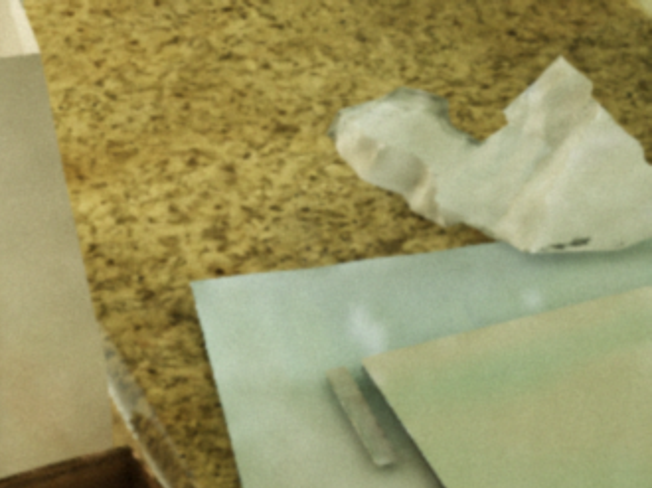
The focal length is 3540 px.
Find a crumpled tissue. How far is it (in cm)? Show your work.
Location: (550, 149)
Opposite edges: (391, 191), (640, 143)
Apparent size = sqrt((640 - 391)**2 + (191 - 143)**2) = 254 px
Real size ~ 17.4 cm
Depth = focal length * real size / apparent size = 3540 * 17.4 / 254 = 242.5 cm
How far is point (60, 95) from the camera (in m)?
2.57
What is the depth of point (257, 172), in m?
2.45
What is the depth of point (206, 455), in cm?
218.1
